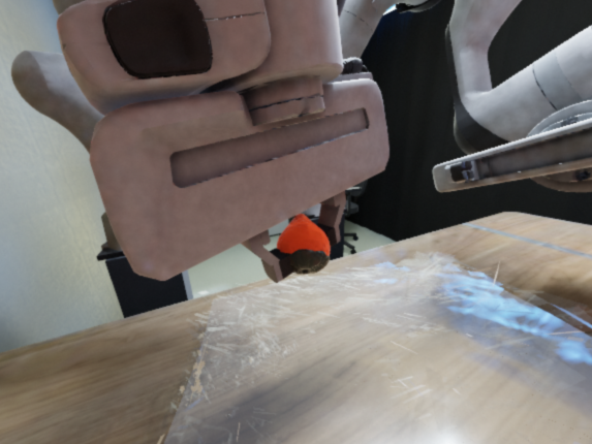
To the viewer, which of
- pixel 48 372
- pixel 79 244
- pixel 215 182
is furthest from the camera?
pixel 79 244

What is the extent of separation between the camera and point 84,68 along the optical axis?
0.056m

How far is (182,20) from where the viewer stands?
66mm

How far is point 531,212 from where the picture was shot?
1.483 m

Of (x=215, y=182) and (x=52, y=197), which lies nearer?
(x=215, y=182)

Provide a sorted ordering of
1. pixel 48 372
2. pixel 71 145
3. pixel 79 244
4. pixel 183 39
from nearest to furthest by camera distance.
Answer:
pixel 183 39
pixel 48 372
pixel 79 244
pixel 71 145

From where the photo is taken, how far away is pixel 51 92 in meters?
0.304

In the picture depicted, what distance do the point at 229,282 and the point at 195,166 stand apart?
6.167 ft

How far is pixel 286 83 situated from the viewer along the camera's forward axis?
98mm

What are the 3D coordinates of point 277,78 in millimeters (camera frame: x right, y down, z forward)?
(-10, -67, 94)

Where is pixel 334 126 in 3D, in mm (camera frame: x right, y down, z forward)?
(24, -66, 143)

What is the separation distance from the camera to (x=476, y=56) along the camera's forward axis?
35.4 centimetres

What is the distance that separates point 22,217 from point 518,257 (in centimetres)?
149.8

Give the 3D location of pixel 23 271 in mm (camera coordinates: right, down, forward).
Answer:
(-1008, 177, 710)

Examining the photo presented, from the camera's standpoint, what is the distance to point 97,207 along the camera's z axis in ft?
4.288

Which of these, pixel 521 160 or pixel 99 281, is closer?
pixel 521 160

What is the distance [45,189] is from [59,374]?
1.173 meters

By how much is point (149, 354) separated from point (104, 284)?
146.2cm

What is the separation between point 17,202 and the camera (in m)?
0.724

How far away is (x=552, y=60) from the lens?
264mm

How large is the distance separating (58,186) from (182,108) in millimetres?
1465

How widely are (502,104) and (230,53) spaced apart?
39.4cm

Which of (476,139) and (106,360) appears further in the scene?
(476,139)
